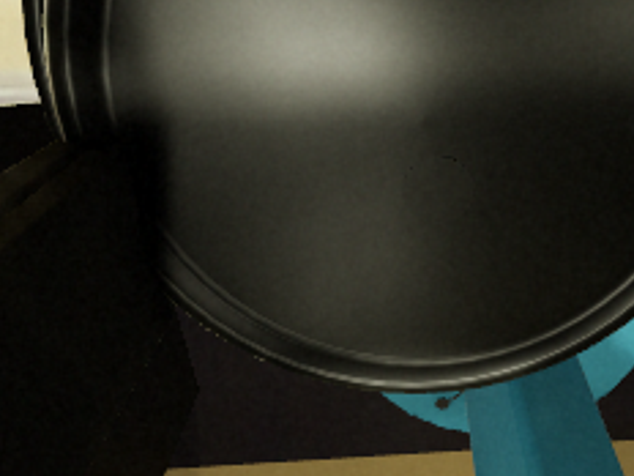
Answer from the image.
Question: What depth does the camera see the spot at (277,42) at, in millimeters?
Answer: approximately 63 mm

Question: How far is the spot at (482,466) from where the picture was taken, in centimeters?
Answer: approximately 80.4 cm

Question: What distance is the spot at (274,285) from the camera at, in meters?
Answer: approximately 0.076 m

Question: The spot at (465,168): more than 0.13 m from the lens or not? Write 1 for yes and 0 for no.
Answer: 0

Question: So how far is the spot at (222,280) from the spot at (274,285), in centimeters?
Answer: approximately 0.6 cm

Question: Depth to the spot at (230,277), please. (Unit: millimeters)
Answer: approximately 77 mm

